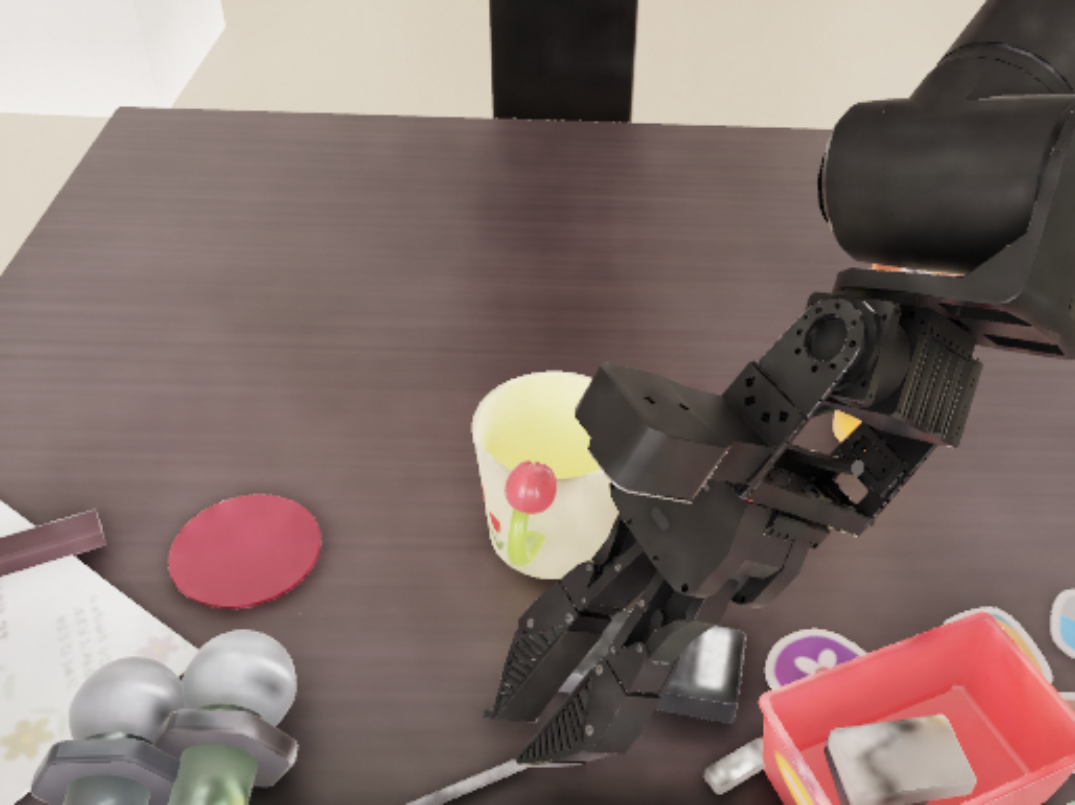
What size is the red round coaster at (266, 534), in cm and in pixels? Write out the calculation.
Real size ≈ 9.0 cm
Edges: (169, 552), (319, 552)
Size in the image = 319 - 169 = 150 px
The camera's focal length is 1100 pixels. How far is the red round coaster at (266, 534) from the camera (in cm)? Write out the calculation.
Depth = focal length · real size / size in the image = 1100 · 9.0 / 150 = 66.0 cm
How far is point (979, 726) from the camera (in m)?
0.601
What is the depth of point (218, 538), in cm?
67.6
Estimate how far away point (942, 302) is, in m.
0.440
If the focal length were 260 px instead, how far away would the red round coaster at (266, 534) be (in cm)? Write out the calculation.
Depth = focal length · real size / size in the image = 260 · 9.0 / 150 = 15.6 cm
